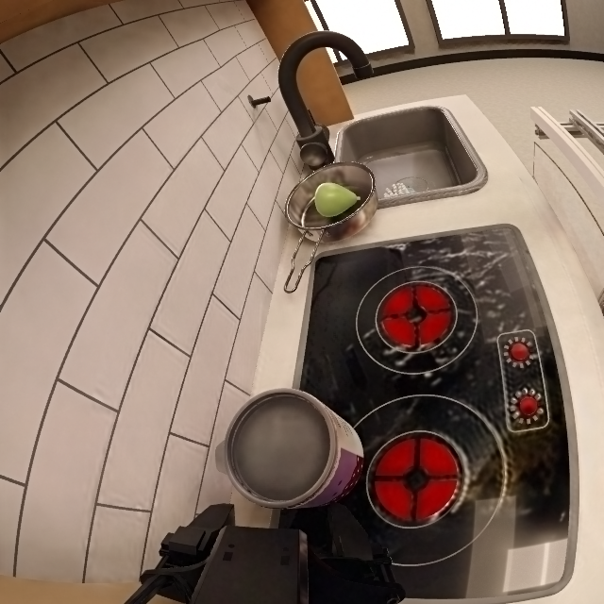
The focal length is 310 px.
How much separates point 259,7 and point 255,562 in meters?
0.558

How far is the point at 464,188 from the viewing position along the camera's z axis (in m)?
0.259

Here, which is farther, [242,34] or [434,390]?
[242,34]

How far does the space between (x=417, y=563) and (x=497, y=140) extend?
0.424 meters

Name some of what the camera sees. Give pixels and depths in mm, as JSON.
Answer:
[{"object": "silver metal pan", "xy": [359, 182], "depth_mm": 316}, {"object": "green pear", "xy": [334, 197], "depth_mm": 281}]

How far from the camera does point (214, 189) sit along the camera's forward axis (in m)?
0.221

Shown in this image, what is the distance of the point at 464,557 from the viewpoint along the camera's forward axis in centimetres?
11.1

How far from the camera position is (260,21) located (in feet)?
1.048

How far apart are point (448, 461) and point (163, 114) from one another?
0.944ft

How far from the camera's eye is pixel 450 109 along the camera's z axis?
1.201ft

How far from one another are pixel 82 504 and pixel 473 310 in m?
0.258

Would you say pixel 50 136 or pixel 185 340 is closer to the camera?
pixel 50 136

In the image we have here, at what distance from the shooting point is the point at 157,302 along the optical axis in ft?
0.531

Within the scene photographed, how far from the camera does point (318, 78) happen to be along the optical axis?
0.397 meters

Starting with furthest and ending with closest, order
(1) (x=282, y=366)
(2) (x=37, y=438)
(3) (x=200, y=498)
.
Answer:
(1) (x=282, y=366), (3) (x=200, y=498), (2) (x=37, y=438)

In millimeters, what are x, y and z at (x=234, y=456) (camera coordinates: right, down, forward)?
(-37, 84, 150)

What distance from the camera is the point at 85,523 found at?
91 mm

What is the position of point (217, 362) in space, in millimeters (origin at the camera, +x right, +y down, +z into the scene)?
(-59, 42, 205)
